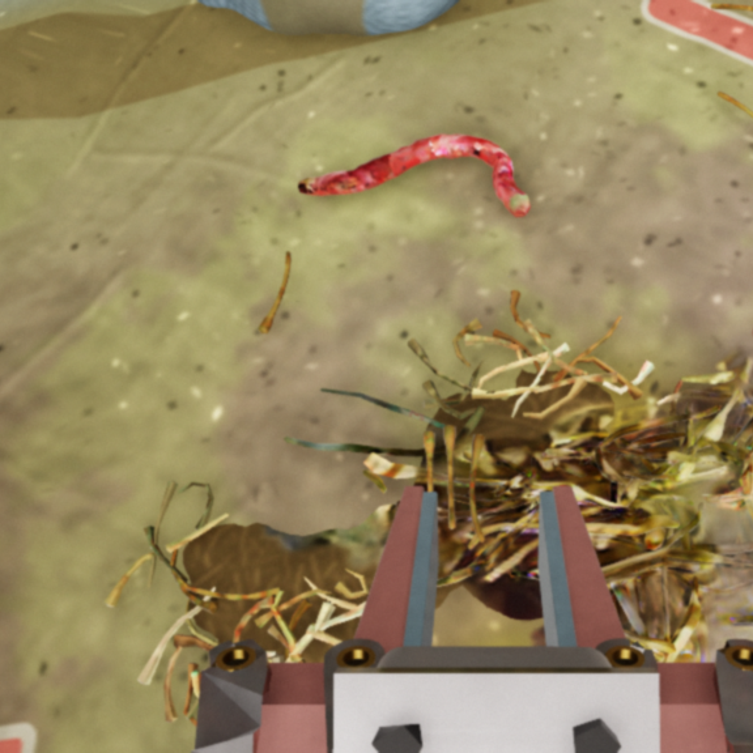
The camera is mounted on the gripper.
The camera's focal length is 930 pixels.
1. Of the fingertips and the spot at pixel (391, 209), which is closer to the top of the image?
the spot at pixel (391, 209)
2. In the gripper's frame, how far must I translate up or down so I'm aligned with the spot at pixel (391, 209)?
up: 4 cm
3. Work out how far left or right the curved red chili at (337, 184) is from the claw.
left: 6 cm
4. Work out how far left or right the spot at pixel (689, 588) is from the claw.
right: 6 cm
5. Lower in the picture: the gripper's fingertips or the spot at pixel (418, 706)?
the spot at pixel (418, 706)
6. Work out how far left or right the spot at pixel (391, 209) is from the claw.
left: 4 cm
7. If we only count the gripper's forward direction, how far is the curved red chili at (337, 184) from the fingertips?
about 19 cm
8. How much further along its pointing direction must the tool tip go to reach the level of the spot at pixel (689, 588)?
about 7 cm
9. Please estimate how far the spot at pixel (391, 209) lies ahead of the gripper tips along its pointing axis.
about 18 cm
